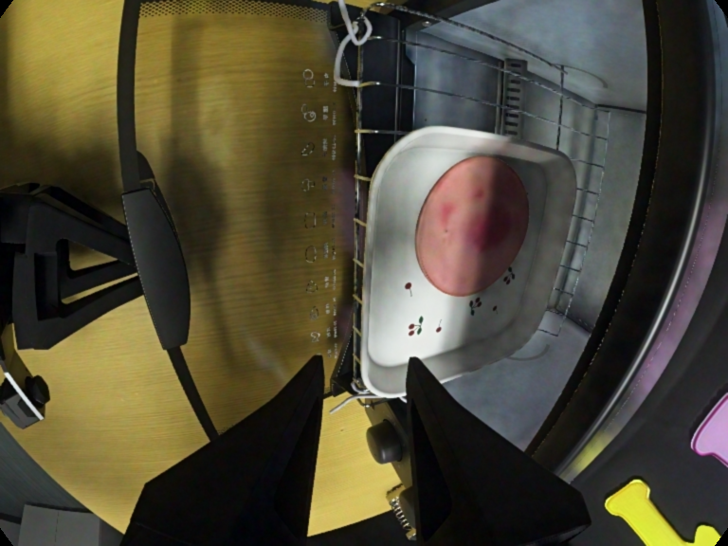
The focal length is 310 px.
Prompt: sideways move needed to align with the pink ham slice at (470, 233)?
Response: 6 cm right

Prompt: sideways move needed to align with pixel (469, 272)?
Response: 6 cm right

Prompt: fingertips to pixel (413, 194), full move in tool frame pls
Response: 2 cm right, 5 cm up, 6 cm forward

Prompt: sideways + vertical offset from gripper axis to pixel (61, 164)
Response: 20 cm left, 9 cm up

